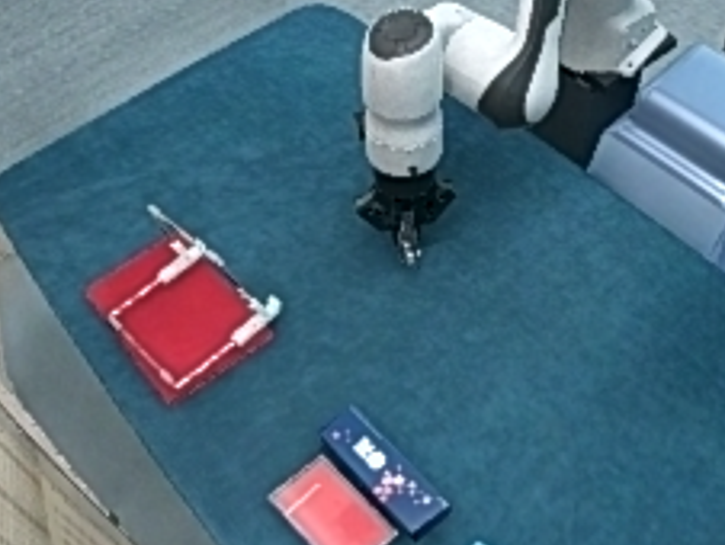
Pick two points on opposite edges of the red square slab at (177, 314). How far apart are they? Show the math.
Physical size ≈ 15.7 cm
Endpoints: (128, 351), (224, 279)
Size in pixels = √((224 - 128)² + (351 - 279)²) = 120 px
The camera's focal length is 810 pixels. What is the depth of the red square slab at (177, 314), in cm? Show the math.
Distance = focal length × physical size / size in pixels = 810 × 15.7 / 120 = 106.0 cm
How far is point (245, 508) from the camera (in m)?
0.85
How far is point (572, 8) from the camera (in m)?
1.19
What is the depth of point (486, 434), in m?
0.87
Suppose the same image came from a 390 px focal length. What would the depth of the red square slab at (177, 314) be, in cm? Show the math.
Distance = focal length × physical size / size in pixels = 390 × 15.7 / 120 = 51.0 cm
